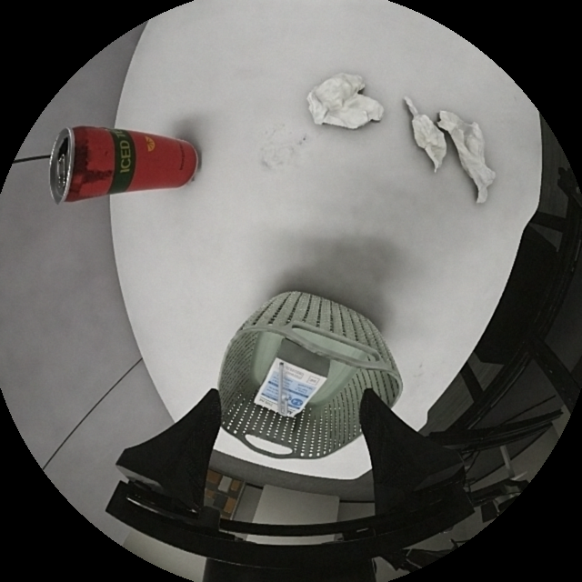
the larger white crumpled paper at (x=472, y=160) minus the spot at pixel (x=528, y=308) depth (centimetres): -22.0
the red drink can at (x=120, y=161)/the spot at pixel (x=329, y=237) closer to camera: red drink can at (x=120, y=161)
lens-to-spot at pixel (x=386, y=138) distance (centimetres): 14.4
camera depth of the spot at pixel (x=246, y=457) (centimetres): 49.6
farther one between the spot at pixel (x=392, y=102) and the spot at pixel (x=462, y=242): spot at pixel (x=462, y=242)
